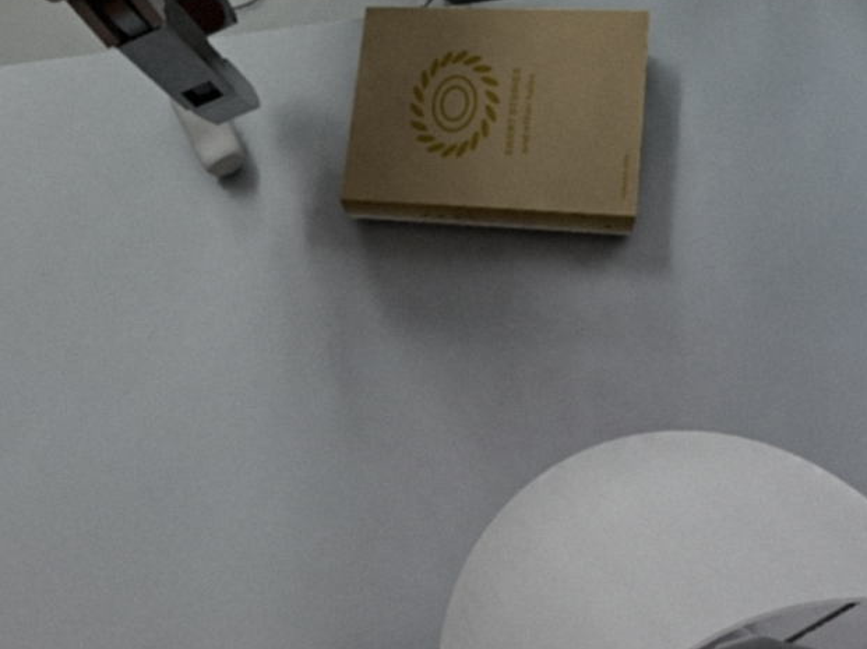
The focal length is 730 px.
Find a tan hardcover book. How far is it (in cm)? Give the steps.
Position in the image: (472, 87)
Opposite edges: (353, 105), (642, 123)
Apparent span = √((642 - 353)² + (123 - 105)²) = 290 px
Actual span ≈ 21.2 cm
Depth = focal length · actual span / apparent span = 730 · 21.2 / 290 = 53.4 cm
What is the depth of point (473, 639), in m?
0.270
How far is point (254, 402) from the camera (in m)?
0.565
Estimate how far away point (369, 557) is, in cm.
53.1
